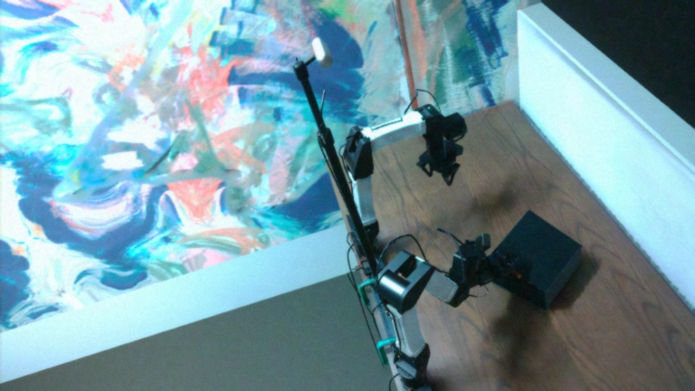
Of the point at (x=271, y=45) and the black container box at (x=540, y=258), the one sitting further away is the point at (x=271, y=45).
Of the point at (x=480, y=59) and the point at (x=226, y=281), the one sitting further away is the point at (x=226, y=281).
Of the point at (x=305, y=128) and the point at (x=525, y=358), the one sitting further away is the point at (x=305, y=128).
